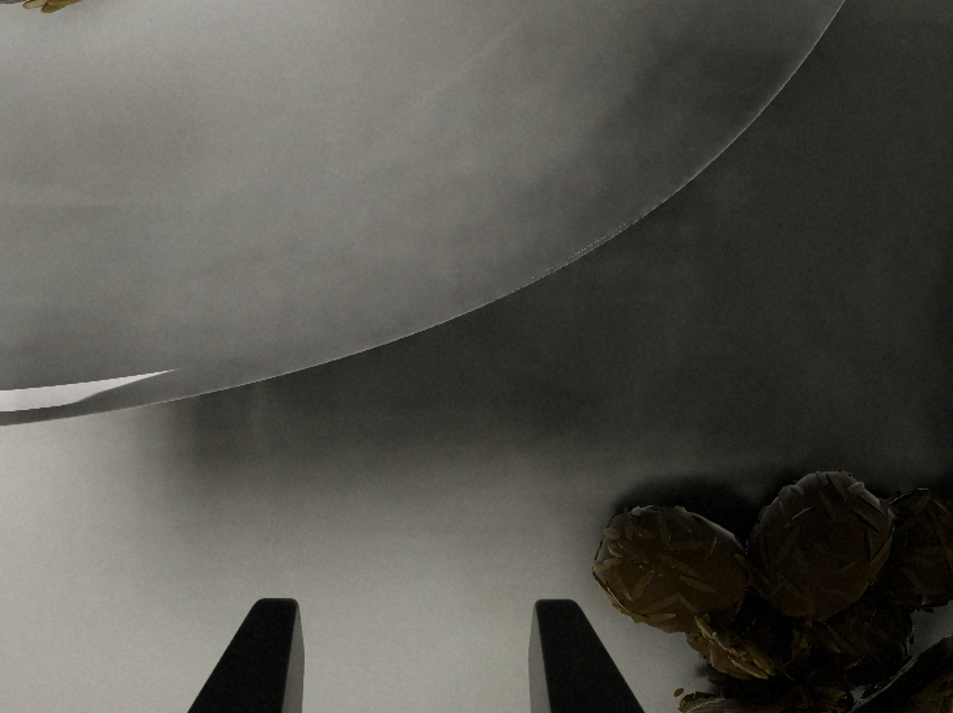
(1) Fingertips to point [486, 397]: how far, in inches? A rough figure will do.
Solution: I'd put it at 3 in.
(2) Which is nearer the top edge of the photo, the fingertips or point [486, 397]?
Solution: Point [486, 397] is closer to the top edge than the fingertips.
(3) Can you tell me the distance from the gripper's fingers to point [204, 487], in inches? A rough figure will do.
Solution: 3 in from the fingertips.
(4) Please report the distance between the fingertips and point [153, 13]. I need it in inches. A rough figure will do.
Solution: Looks like 4 in.
